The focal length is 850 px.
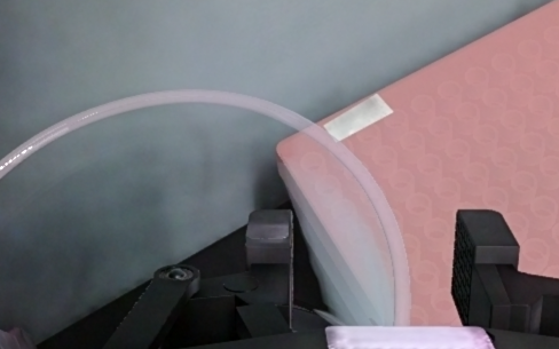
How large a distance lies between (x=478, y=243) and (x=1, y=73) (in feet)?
0.372

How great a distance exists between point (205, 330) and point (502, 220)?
0.058m

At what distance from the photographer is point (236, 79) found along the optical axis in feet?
0.779

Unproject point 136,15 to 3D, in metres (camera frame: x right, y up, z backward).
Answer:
(-0.033, 0.037, -0.201)

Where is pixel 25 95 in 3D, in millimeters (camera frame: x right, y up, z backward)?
(-60, 19, -203)

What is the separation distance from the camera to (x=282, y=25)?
230mm

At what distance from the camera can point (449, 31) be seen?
0.273 meters

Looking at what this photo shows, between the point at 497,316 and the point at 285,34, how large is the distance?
0.405 ft

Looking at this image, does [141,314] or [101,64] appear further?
[101,64]

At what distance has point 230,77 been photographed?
0.235 m

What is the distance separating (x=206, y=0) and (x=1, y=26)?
5.0 cm

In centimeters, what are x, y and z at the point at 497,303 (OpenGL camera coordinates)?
(3.4, -2.0, -13.0)

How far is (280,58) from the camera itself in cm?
24.0

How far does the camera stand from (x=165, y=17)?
207mm

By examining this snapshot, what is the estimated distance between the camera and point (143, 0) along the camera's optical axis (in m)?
0.199

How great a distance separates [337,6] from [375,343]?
0.146 meters

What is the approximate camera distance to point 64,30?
0.194 meters

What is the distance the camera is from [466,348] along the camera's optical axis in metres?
0.105

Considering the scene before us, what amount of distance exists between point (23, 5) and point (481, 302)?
4.47 inches
